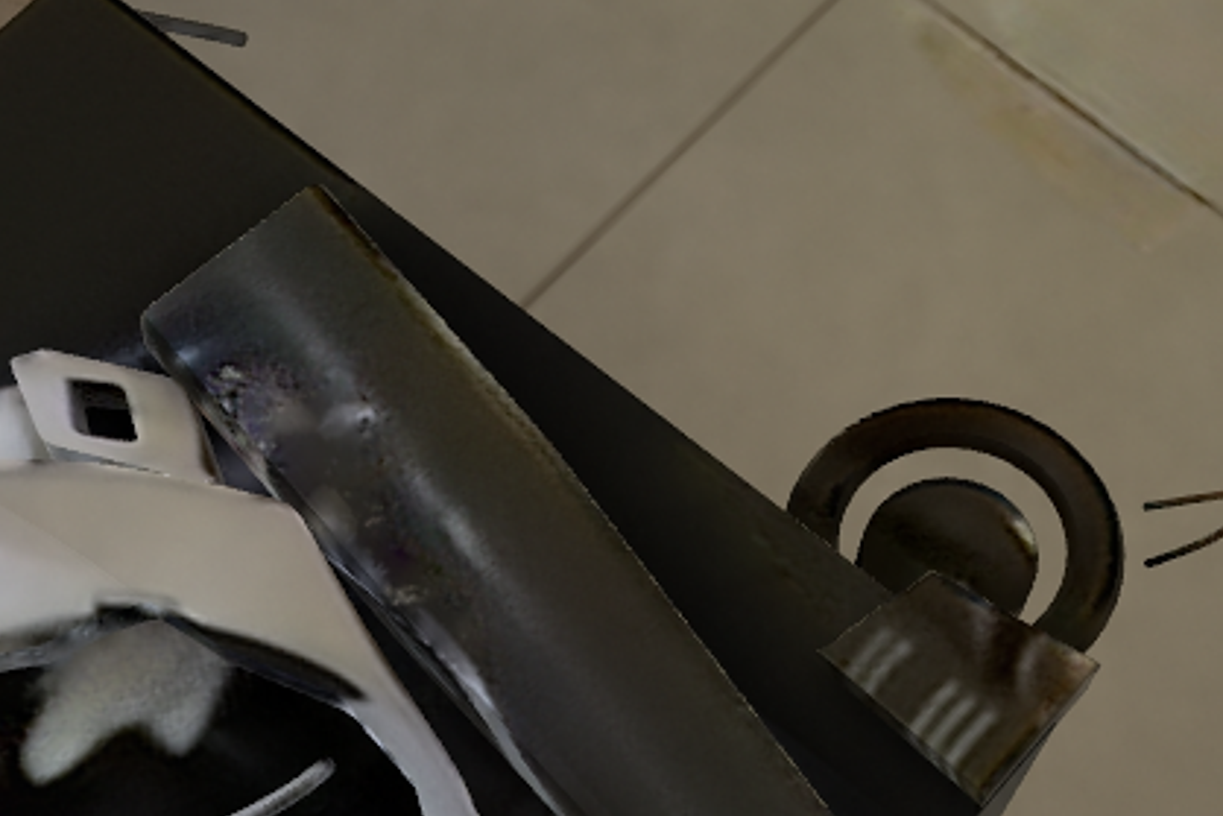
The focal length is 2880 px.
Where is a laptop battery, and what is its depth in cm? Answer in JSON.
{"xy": [700, 802], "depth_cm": 51.6}
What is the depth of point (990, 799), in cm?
53.7
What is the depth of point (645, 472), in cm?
56.3
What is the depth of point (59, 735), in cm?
53.6
